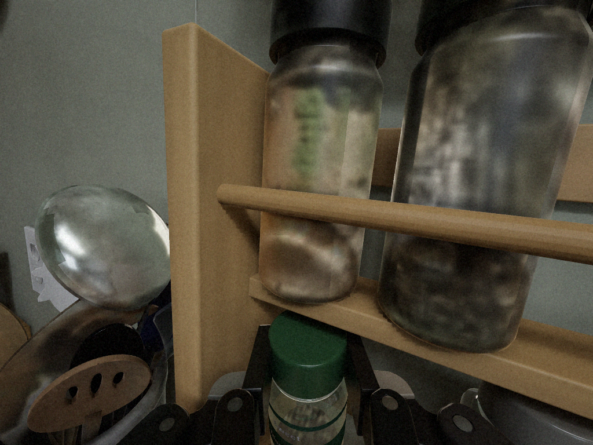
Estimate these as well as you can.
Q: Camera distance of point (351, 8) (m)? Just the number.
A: 0.072
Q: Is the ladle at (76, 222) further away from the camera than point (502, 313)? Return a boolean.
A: true
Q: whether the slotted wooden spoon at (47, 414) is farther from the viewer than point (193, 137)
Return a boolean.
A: true
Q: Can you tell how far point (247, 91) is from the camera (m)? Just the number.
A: 0.092
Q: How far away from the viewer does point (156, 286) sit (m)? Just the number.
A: 0.174
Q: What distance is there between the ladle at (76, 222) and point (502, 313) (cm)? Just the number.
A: 19.9
